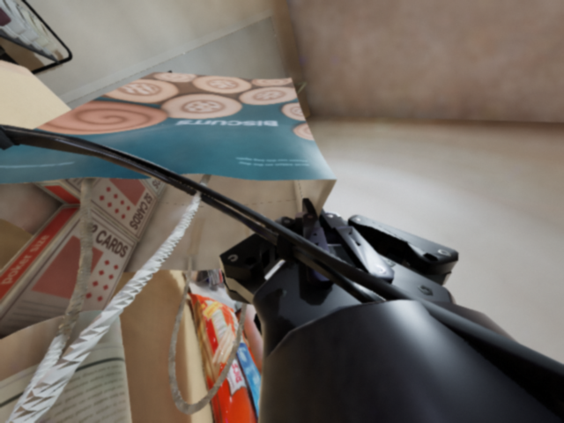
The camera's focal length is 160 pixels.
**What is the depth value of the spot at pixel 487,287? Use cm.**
Somewhere near 54.3 centimetres.

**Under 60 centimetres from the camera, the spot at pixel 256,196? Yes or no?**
yes

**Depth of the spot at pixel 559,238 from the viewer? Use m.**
That's 0.567 metres.

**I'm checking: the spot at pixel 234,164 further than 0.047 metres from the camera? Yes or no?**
yes

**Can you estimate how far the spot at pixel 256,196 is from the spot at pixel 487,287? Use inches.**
Just about 32.3 inches.

